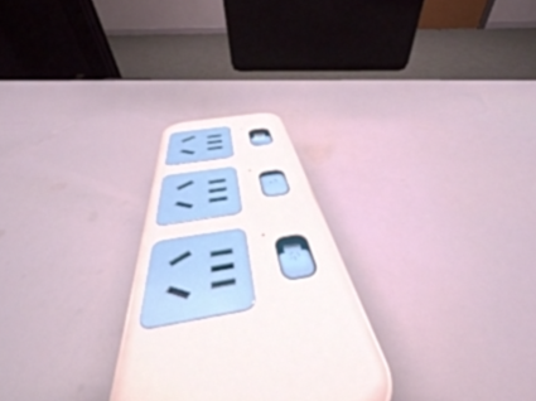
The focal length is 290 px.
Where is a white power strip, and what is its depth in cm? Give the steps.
Location: (247, 276)
Edge pixels: (131, 291), (377, 340)
Span in pixels = √((377 - 131)² + (340 - 291)²) = 251 px
Real span ≈ 7.5 cm
Distance from the camera = focal length × real span / span in pixels = 290 × 7.5 / 251 = 8.7 cm
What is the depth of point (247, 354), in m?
0.077
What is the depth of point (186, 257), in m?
0.103
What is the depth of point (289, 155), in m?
0.145
